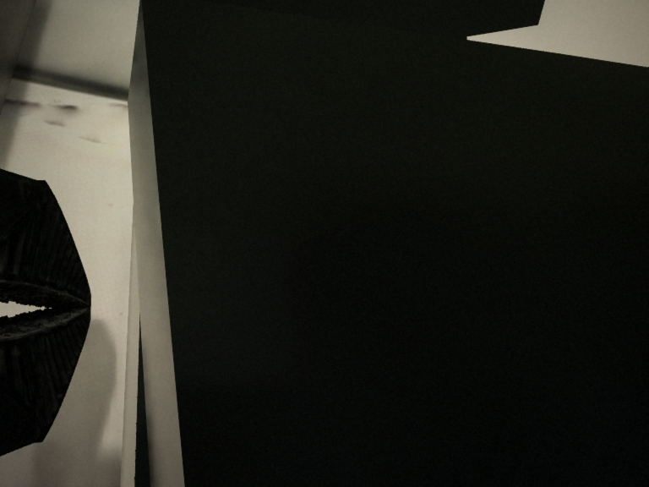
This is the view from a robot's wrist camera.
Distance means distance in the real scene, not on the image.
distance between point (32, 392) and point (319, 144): 4.8 in
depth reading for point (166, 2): 9.8 in
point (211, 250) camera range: 7.3 in
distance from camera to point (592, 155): 10.7 in
